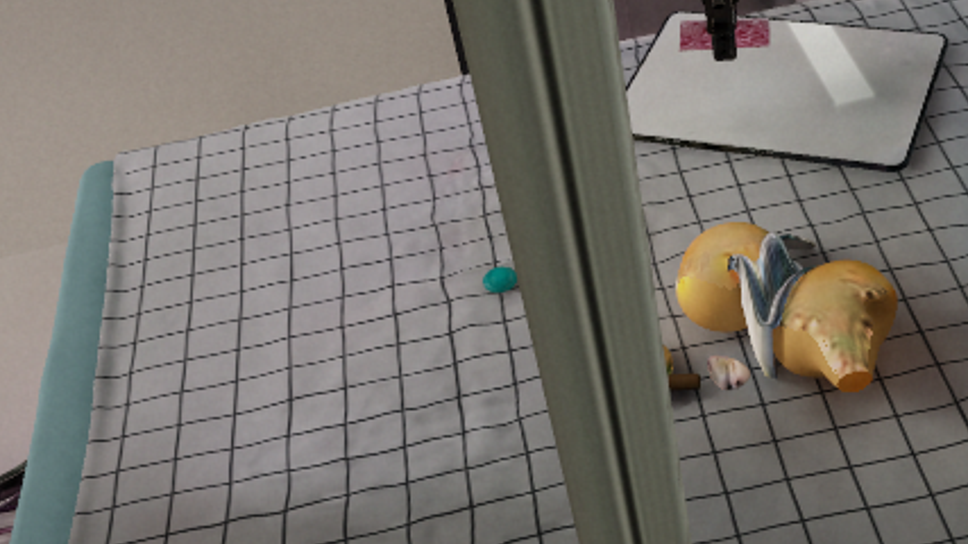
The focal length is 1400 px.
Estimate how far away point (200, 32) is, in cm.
295.8
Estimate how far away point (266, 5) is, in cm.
300.6
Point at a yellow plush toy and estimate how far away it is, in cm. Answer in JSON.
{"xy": [839, 336], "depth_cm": 103.4}
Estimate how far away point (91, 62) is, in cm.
293.0
